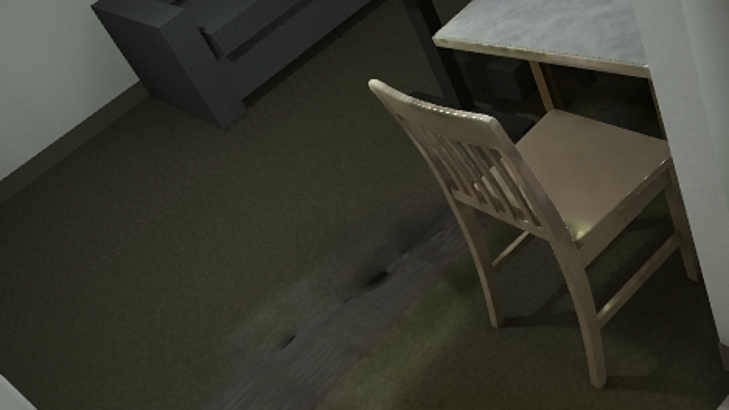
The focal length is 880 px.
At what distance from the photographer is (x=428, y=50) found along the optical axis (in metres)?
3.11

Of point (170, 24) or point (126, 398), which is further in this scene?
point (170, 24)

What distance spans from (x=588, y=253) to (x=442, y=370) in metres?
0.65

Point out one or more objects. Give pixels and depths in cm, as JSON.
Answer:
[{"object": "chair", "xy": [611, 180], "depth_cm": 211.6}]

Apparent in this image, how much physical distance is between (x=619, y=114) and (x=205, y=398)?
1698mm

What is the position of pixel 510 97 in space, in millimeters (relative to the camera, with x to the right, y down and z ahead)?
(534, -395, 3171)

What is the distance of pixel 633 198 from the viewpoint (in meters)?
2.08

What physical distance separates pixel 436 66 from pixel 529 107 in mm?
418

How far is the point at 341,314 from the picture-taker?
112.46 inches

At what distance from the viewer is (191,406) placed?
2825 mm

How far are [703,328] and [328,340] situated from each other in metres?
1.14

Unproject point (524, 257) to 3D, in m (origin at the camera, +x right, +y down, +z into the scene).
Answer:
(0.498, 0.162, 2.703)

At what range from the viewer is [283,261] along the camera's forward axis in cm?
320.0

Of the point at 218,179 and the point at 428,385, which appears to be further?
the point at 218,179

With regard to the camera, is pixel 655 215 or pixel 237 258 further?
pixel 237 258

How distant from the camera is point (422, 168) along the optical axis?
3.28 meters

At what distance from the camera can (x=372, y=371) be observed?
8.560 feet

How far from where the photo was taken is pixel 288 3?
13.621 feet
